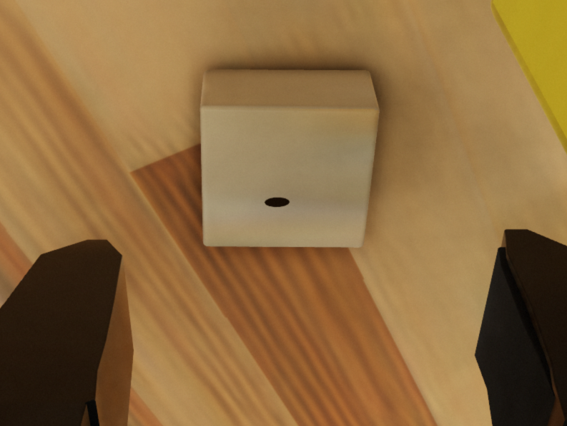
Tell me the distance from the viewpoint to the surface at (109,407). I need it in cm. 10.6
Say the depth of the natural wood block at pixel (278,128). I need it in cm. 15.1
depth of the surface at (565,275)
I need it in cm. 11.8
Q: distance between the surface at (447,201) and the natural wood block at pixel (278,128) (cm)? 4.5
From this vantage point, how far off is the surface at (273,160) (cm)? 15.5
